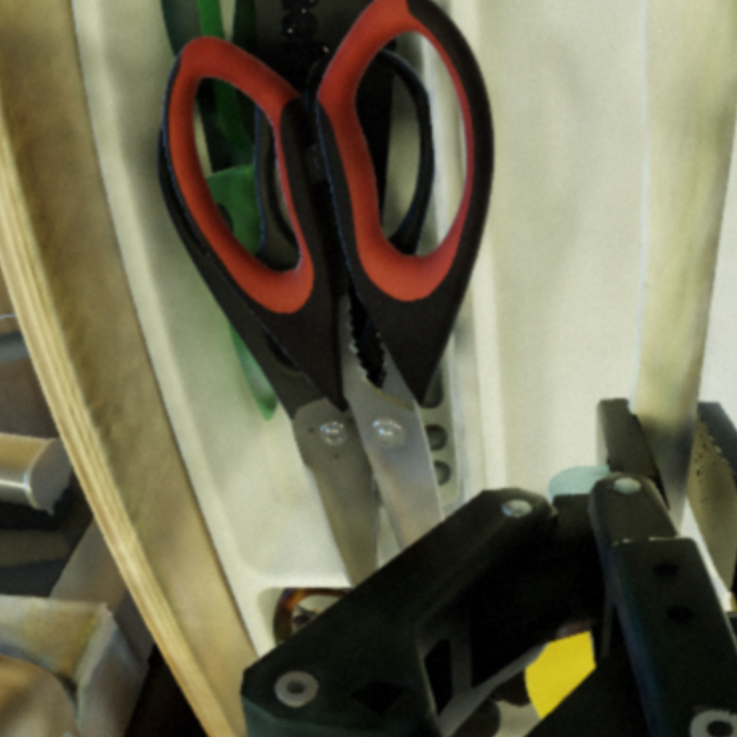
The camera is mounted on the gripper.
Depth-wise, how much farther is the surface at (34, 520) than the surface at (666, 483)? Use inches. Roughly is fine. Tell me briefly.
7 inches farther.
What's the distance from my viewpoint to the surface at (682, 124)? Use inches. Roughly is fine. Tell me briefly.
Roughly 5 inches from the viewpoint.
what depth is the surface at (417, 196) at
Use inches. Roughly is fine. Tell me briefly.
Somewhere near 9 inches.
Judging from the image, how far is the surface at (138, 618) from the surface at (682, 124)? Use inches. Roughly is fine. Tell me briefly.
approx 11 inches
